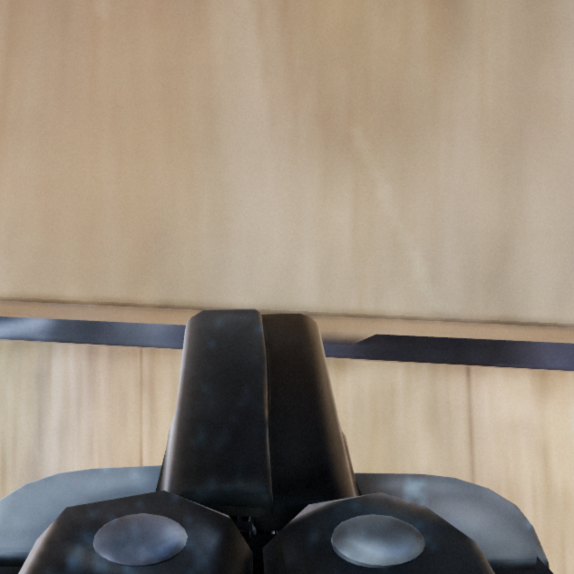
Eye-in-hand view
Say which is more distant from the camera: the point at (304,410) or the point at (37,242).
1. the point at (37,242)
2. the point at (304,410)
1. the point at (37,242)
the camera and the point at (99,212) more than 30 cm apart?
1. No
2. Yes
1. No
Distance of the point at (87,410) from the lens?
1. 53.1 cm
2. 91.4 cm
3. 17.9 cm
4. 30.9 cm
2. 91.4 cm
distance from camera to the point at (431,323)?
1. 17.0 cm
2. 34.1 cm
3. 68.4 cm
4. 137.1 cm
1. 17.0 cm
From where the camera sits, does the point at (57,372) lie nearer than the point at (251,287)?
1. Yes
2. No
2. No
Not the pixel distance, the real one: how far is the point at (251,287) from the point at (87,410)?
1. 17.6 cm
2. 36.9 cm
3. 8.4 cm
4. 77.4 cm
4. 77.4 cm
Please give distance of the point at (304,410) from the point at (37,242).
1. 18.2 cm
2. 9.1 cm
2. 9.1 cm
